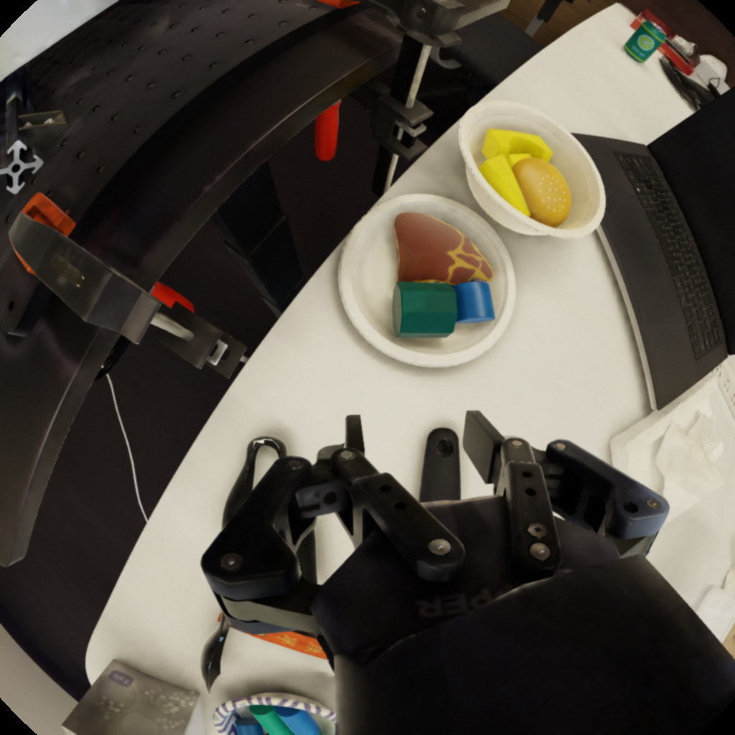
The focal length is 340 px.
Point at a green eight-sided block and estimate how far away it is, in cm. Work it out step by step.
Pixel: (425, 314)
Opposite edges: (424, 282), (424, 338)
Size in the image = 338 - 282 = 56 px
Real size ≈ 4.1 cm
Depth = focal length · real size / size in the image = 340 · 4.1 / 56 = 24.9 cm
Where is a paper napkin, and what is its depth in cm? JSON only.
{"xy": [686, 461], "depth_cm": 26.1}
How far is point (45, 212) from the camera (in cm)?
8.9
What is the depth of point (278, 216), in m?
0.368
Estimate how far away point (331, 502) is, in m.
0.114
